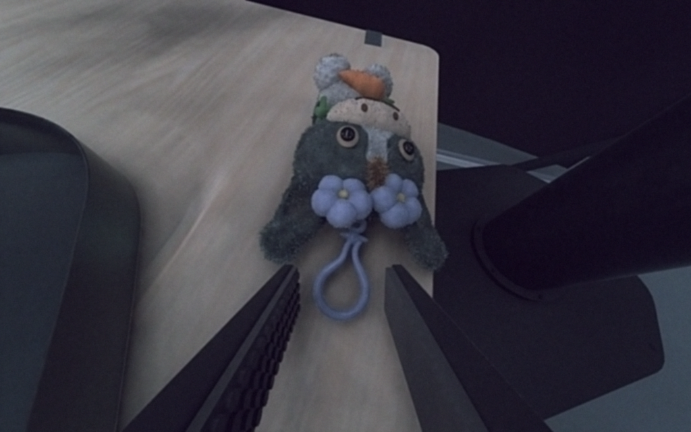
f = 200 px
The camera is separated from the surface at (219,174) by 13 cm.
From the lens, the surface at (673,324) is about 80 cm away.
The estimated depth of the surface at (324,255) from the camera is 11 cm.
